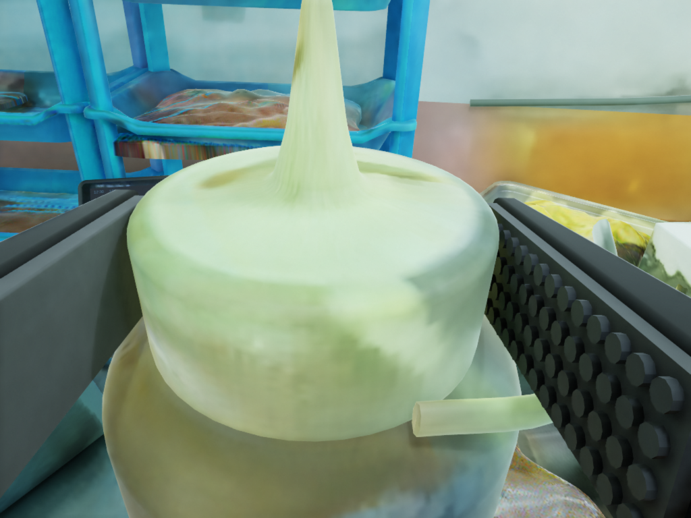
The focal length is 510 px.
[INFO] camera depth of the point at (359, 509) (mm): 75
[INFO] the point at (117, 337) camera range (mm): 82
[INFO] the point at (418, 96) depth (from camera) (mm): 463
